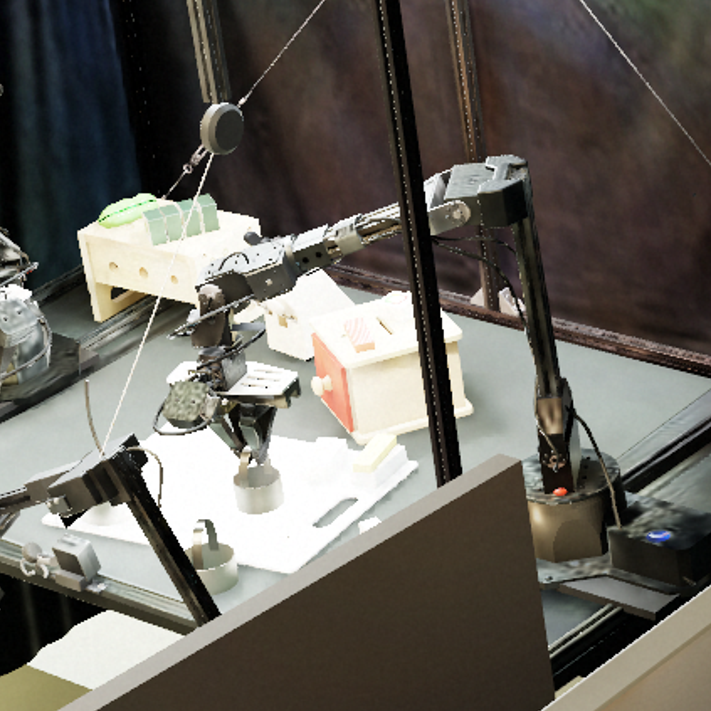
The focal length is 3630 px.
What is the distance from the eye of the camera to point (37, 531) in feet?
13.95

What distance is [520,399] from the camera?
439.8 centimetres

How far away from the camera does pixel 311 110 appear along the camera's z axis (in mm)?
4703

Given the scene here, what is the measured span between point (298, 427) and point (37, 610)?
747 mm

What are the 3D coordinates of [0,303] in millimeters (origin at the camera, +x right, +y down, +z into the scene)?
(-406, -60, 4146)

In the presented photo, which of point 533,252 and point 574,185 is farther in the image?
point 574,185

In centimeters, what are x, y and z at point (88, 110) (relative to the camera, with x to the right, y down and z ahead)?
(-35.8, -32.9, 484.9)

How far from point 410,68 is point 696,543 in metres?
0.92

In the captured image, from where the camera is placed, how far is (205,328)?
3.94 m

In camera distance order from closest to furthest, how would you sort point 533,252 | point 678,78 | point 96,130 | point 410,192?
point 410,192
point 533,252
point 678,78
point 96,130

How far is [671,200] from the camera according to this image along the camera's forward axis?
170.81 inches

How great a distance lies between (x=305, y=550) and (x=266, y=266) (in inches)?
15.50

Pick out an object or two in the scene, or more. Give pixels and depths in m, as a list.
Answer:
- small biscuit cutter [247, 483]: 4.037 m

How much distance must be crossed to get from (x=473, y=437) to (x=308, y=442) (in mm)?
199

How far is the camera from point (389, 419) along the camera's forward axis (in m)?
4.35

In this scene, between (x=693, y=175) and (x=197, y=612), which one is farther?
(x=693, y=175)

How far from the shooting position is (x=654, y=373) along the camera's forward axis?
4.41 meters

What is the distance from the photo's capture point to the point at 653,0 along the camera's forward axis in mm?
4226
